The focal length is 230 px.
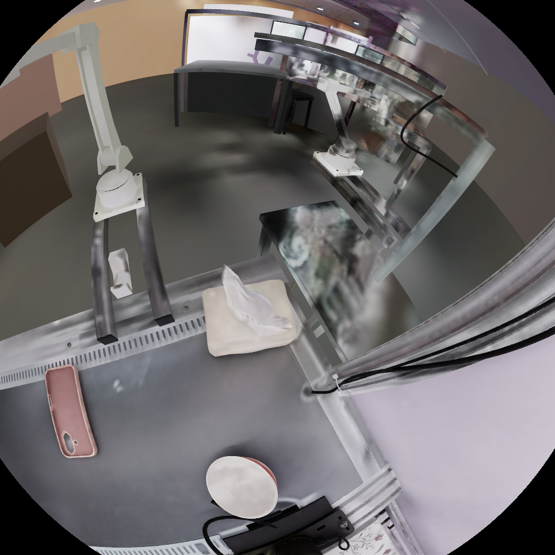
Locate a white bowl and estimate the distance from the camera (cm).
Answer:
[241, 483], 24.0 cm

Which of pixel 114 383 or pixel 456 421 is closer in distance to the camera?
pixel 456 421

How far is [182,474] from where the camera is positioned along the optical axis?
0.23 m

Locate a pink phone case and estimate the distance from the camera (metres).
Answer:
(69, 391), 0.241 metres

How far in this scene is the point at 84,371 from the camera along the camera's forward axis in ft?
0.89

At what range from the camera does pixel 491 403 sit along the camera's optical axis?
129mm

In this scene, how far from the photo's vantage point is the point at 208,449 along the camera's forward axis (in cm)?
26.7

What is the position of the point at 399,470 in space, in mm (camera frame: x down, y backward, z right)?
(353, -268, 223)

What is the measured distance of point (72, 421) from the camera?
216mm

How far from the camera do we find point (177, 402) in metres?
0.29

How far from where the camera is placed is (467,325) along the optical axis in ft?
0.45

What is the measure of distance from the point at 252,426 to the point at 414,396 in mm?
238

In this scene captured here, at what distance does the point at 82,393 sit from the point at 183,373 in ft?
0.65

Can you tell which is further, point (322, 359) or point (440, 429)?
point (322, 359)

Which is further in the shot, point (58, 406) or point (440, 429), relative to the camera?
point (58, 406)

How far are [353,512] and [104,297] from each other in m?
0.58

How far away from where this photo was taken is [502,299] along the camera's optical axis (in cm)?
10.8

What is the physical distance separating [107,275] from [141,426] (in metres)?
0.28

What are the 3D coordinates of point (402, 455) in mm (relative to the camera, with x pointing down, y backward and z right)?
(297, -258, 209)
